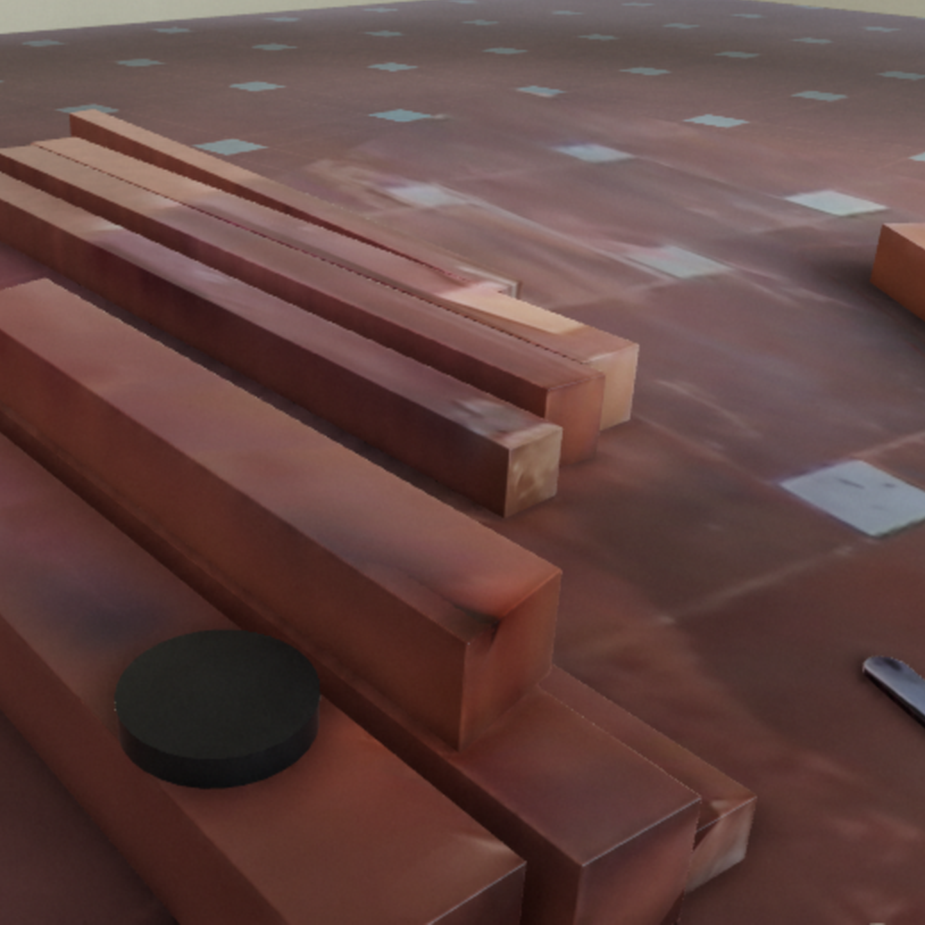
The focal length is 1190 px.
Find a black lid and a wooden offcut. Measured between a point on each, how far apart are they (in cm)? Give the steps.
Black lid: pixel (200, 738), depth ≈ 38.3 cm
Wooden offcut: pixel (468, 590), depth ≈ 40.5 cm
Gap in the image plane ≈ 9.9 cm
Depth gap = 40.5 - 38.3 = 2.2 cm
Straight-line distance = √(gap in the image plane² + depth gap²) = √(9.9² + 2.2²) = 10.1 cm
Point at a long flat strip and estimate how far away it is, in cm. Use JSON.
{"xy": [916, 708], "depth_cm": 50.4}
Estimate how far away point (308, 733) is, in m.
0.40
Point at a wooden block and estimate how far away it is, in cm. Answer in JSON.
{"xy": [431, 422], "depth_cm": 67.7}
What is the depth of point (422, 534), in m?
0.44
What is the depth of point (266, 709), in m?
0.40
